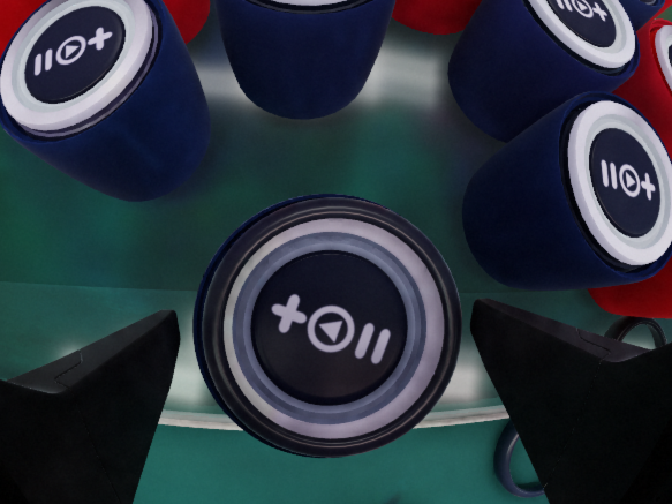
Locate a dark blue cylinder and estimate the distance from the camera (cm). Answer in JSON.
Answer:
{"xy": [329, 365], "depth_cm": 11.6}

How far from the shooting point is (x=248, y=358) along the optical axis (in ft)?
0.373

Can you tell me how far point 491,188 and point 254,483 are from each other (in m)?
0.225

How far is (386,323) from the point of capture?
12.0 cm

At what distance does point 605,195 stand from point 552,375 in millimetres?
96

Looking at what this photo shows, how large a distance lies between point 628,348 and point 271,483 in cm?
23.0

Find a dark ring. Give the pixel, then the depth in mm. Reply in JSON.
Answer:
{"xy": [379, 215], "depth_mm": 117}

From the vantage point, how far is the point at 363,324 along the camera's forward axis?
0.389 feet

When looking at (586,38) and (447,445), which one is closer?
(586,38)

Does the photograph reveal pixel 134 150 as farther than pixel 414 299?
Yes

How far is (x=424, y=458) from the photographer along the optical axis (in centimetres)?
23.9

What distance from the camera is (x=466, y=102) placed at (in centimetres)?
22.4

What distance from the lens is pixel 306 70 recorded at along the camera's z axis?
0.547ft

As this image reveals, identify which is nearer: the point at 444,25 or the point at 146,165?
the point at 146,165

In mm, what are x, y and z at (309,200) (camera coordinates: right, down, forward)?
(-8, -15, 118)

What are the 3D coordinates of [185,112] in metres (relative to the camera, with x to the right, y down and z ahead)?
(-0.066, -0.062, 0.160)

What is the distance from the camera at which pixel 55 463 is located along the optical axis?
0.046 metres

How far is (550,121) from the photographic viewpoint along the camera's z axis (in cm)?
14.5

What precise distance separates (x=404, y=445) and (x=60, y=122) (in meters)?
0.256
